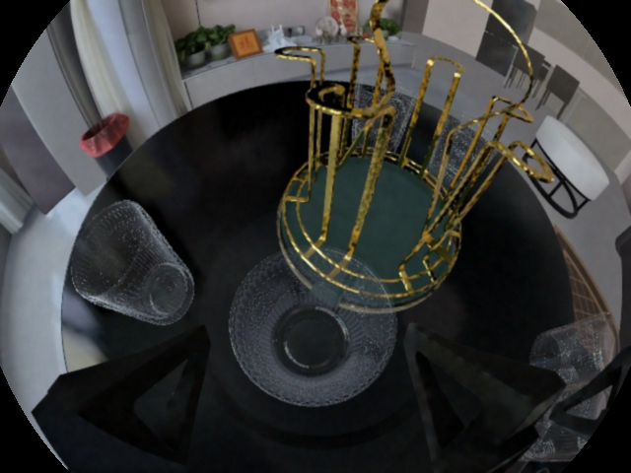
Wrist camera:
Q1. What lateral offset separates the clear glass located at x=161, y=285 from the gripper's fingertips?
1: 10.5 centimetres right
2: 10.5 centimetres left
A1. 2

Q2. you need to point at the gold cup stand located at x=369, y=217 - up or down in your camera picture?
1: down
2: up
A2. 2

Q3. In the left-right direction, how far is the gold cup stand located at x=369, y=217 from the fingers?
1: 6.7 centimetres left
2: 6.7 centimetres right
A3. 2

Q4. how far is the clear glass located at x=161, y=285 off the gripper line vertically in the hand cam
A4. 0.2 centimetres up.

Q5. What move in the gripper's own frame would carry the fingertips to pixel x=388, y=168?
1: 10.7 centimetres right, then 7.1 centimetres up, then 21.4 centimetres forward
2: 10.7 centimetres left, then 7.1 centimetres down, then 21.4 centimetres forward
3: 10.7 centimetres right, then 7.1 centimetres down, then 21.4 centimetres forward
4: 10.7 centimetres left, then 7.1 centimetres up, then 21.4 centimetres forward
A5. 1

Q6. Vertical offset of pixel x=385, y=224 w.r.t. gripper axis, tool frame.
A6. 1.4 centimetres up.

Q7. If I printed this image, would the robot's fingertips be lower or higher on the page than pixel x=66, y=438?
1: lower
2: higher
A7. 2

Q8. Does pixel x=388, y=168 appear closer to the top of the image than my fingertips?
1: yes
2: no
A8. 1

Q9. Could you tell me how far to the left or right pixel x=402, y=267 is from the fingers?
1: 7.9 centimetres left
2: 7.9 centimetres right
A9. 2

